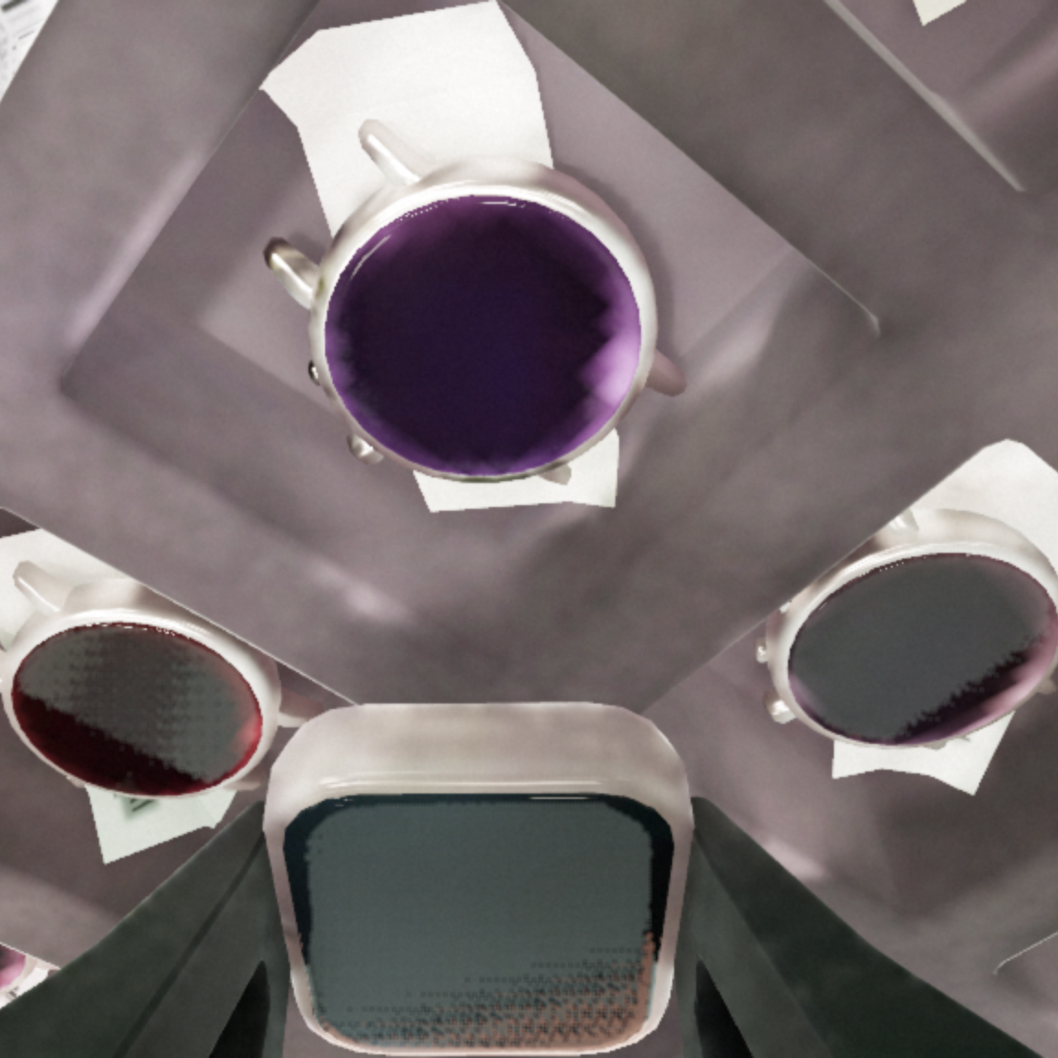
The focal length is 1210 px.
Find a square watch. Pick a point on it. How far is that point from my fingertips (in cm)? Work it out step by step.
Where the fingertips would meet: at (479, 850), depth: about 11.6 cm
Square watch: at (504, 935), depth: about 10.9 cm
Forward = object depth - fingertip depth = 10.9 - 11.6 = -0.7 cm
Right of the fingertips: about 0.2 cm
Down from the fingertips: about 0.6 cm
Total distance = sqrt(forward^2 + right^2 + down^2) = sqrt((-0.7)^2 + 0.2^2 + 0.6^2) = 0.9 cm
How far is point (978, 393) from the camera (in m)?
0.12
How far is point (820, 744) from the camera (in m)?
0.19
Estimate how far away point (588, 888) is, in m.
0.10
